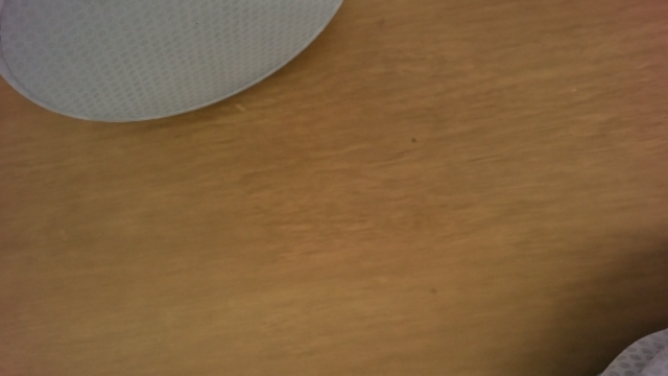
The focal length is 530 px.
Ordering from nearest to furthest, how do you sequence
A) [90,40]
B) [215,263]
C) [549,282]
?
[90,40] → [549,282] → [215,263]

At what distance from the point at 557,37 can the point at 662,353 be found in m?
0.164

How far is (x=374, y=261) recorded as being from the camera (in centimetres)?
26.6

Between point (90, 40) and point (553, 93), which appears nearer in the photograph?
point (90, 40)

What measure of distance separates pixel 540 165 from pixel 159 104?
0.641 feet

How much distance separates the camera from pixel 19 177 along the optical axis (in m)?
0.308

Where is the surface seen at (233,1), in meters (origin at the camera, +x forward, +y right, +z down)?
(0.220, -0.042, -0.078)

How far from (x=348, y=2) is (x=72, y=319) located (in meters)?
0.232

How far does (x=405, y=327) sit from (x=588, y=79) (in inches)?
6.16

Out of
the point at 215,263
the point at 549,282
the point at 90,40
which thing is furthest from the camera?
the point at 215,263

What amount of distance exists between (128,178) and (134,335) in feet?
0.284

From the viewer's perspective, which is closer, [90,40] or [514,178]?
[90,40]

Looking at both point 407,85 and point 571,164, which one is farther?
point 407,85

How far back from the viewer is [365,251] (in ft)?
0.878

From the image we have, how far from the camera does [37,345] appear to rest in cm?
28.4

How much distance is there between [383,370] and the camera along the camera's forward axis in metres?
0.254

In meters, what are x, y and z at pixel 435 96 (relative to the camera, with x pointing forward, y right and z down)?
(0.280, 0.054, -0.049)

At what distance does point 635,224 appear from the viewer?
0.823ft

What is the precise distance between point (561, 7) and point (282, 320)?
220mm

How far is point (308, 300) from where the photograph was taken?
0.875 ft

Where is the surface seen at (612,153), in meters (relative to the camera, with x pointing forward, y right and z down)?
(0.260, 0.137, -0.017)

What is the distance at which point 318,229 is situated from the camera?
10.79 inches

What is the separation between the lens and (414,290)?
26.0 centimetres
